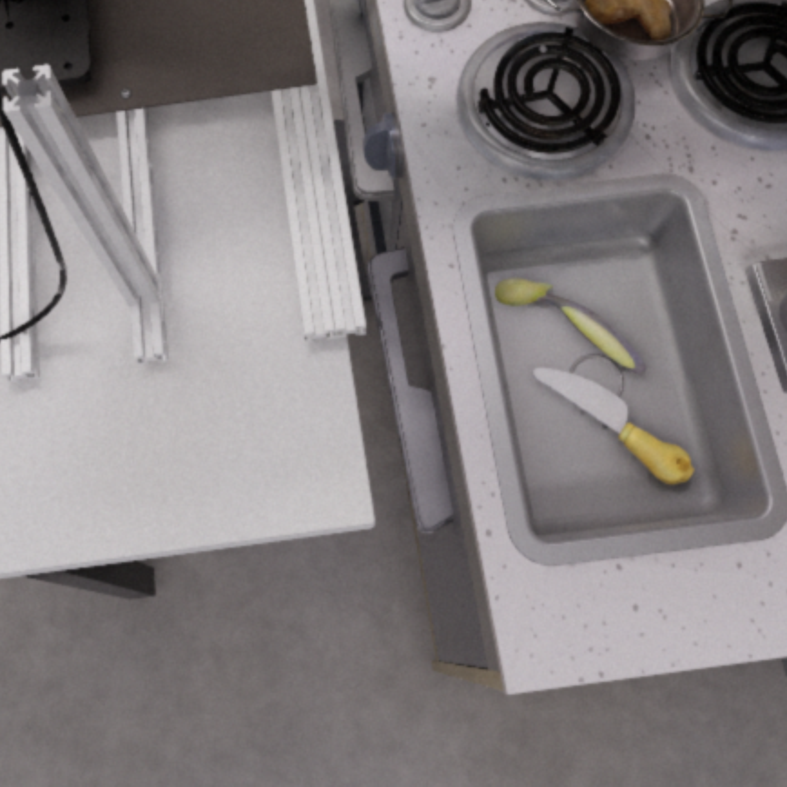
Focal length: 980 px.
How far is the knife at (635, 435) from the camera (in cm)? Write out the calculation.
Actual size: about 12.2 cm
Opposite edges: (552, 368), (688, 478)
Apparent size = sqrt((688 - 552)^2 + (478 - 368)^2) = 175 px
Depth = focal length * actual size / apparent size = 980 * 12.2 / 175 = 68.3 cm
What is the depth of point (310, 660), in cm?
118.3
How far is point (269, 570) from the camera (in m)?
1.223
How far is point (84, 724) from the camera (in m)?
1.170
